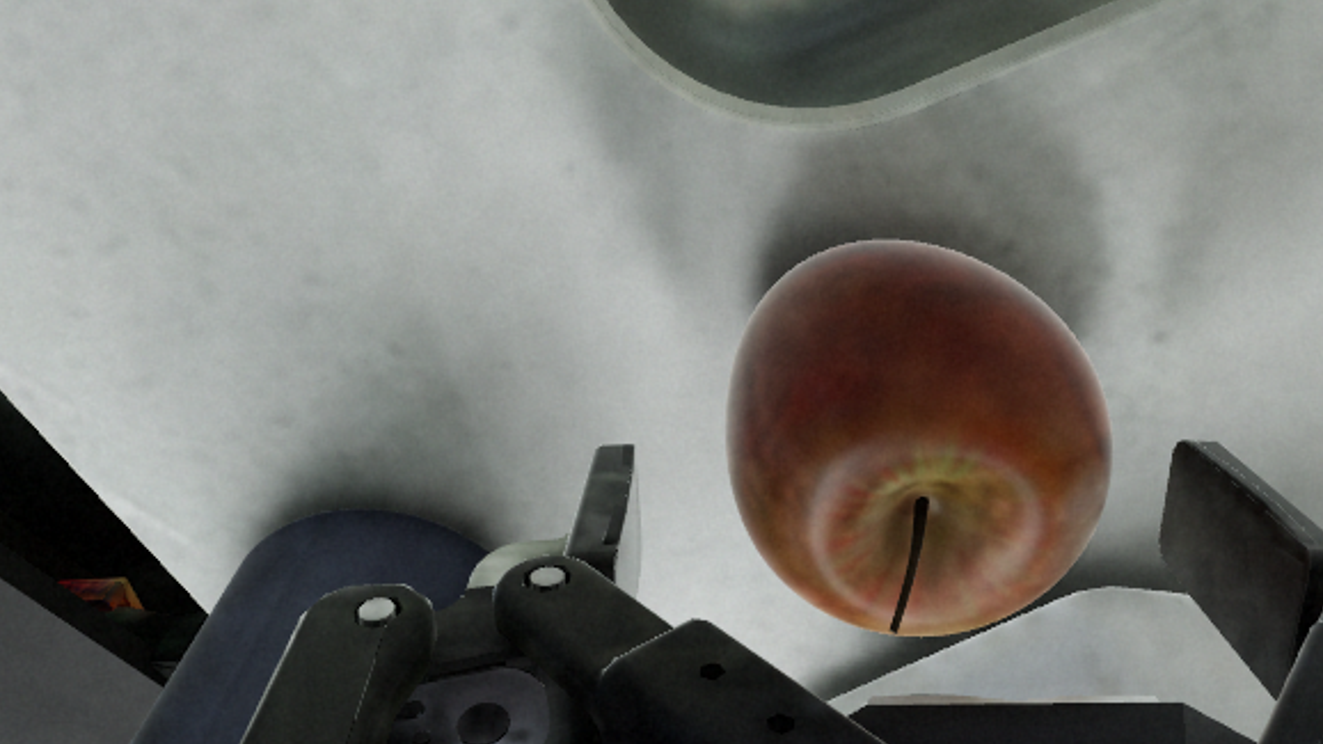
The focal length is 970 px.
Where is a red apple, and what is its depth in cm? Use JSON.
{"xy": [848, 399], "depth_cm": 14.1}
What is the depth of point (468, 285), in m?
0.19
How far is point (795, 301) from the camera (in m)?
0.16
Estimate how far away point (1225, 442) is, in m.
0.21
